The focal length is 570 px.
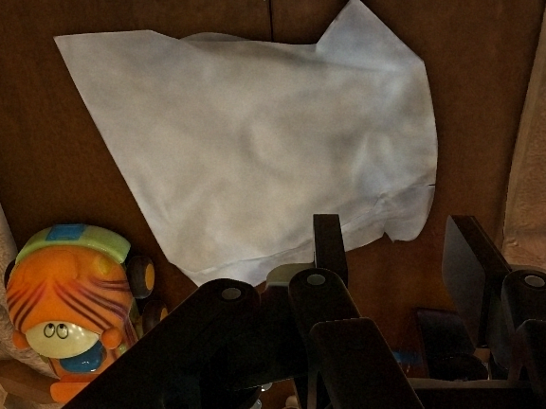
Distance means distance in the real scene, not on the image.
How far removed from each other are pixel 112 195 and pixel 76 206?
1.11 inches

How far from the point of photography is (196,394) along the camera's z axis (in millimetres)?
105

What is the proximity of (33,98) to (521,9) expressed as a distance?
0.277m

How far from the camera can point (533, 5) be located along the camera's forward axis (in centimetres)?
28.8

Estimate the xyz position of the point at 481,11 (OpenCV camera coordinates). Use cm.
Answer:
(10.8, -10.0, 29.2)

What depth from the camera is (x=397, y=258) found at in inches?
15.31

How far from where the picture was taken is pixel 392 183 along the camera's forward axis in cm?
34.7

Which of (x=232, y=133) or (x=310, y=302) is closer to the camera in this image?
(x=310, y=302)

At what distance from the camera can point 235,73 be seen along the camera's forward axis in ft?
1.028

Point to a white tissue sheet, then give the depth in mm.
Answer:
[213, 136], 338 mm

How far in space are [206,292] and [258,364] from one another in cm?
1.9

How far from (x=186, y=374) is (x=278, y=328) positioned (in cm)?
2.6

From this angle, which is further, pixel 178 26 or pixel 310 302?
pixel 178 26

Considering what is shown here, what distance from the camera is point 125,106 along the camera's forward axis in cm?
33.2

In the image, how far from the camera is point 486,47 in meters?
0.302

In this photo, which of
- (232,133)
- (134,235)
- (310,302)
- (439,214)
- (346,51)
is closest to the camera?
(310,302)

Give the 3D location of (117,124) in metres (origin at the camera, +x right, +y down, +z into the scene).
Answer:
(-0.093, -0.048, 0.340)

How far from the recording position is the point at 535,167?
33.0cm
